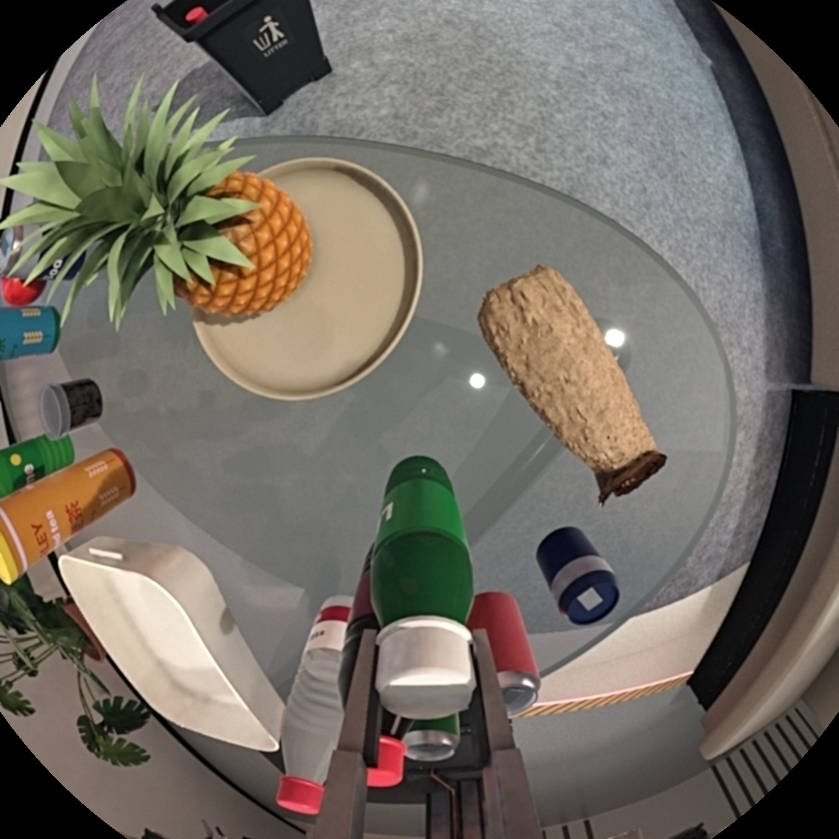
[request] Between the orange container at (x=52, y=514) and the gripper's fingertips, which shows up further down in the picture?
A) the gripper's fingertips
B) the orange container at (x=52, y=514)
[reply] A
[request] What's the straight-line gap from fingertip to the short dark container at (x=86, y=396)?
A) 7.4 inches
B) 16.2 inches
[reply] B
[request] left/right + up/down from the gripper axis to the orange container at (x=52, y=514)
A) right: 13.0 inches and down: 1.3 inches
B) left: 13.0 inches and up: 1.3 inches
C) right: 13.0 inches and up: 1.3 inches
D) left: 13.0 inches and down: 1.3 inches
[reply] D
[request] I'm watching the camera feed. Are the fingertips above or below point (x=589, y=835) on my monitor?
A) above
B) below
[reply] A
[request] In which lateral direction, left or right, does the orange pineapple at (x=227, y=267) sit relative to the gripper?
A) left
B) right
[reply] A
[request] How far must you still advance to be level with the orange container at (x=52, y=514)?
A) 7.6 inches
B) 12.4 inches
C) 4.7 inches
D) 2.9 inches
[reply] D
